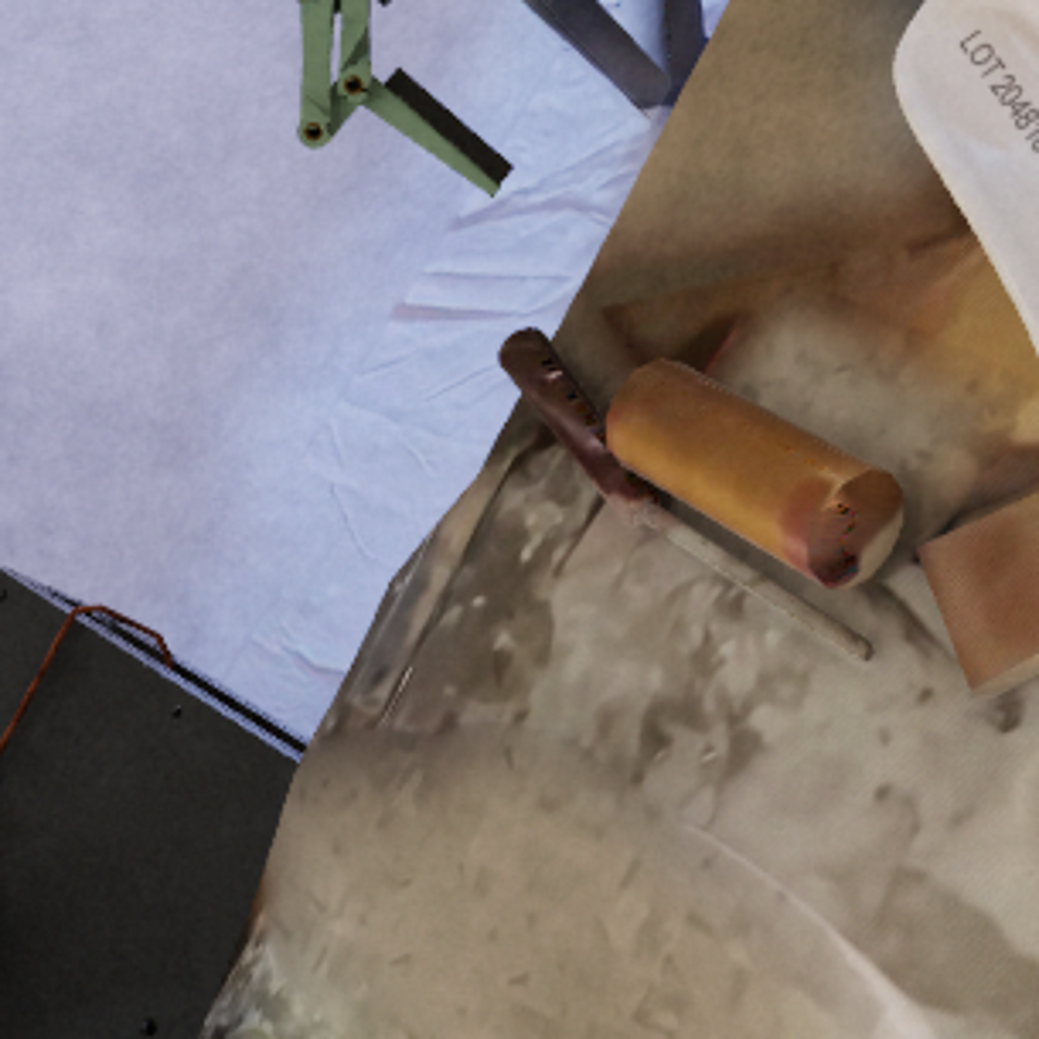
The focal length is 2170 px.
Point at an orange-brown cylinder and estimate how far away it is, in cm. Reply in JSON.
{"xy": [754, 451], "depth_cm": 70.6}
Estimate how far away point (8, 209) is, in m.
2.484
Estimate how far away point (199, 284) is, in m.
2.183
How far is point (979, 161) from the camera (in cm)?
69.6
